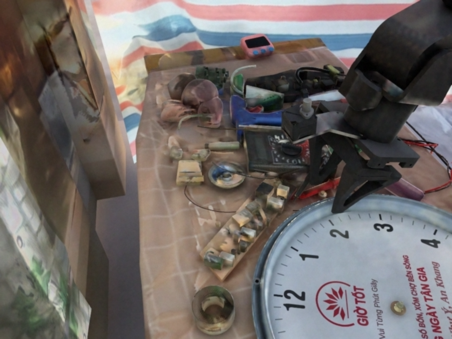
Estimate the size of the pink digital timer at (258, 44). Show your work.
True size ≈ 6.4 cm
Edge pixels: (242, 49), (271, 42)
Size in pixels = √((271 − 242)² + (49 − 42)²) = 30 px
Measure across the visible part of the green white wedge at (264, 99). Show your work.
True size ≈ 6.9 cm
Edge pixels: (245, 95), (283, 104)
Size in pixels = √((283 − 245)² + (104 − 95)²) = 39 px
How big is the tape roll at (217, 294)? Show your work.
True size ≈ 4.1 cm
Edge pixels: (192, 314), (234, 305)
Size in pixels = √((234 − 192)² + (314 − 305)²) = 43 px
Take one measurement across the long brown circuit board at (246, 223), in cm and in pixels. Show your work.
True size ≈ 4.5 cm
Edge pixels: (234, 213), (260, 235)
Size in pixels = √((260 − 234)² + (235 − 213)²) = 34 px
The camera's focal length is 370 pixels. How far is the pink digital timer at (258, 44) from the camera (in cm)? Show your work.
Distance = focal length × true size / size in pixels = 370 × 6.4 / 30 = 78.9 cm
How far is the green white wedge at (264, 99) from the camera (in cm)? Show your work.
Distance = focal length × true size / size in pixels = 370 × 6.9 / 39 = 65.5 cm
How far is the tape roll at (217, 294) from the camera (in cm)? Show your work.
Distance = focal length × true size / size in pixels = 370 × 4.1 / 43 = 35.3 cm
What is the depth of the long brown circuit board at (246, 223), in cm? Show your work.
Distance = focal length × true size / size in pixels = 370 × 4.5 / 34 = 49.0 cm
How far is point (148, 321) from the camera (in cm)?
38.1
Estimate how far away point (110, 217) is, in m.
1.101
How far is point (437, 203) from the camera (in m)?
0.484
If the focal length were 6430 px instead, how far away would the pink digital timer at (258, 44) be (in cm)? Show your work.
Distance = focal length × true size / size in pixels = 6430 × 6.4 / 30 = 1371.7 cm
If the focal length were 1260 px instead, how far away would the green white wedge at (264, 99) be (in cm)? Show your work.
Distance = focal length × true size / size in pixels = 1260 × 6.9 / 39 = 222.9 cm
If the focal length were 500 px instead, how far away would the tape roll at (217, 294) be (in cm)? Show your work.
Distance = focal length × true size / size in pixels = 500 × 4.1 / 43 = 47.7 cm
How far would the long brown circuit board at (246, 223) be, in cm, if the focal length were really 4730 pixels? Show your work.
Distance = focal length × true size / size in pixels = 4730 × 4.5 / 34 = 626.0 cm
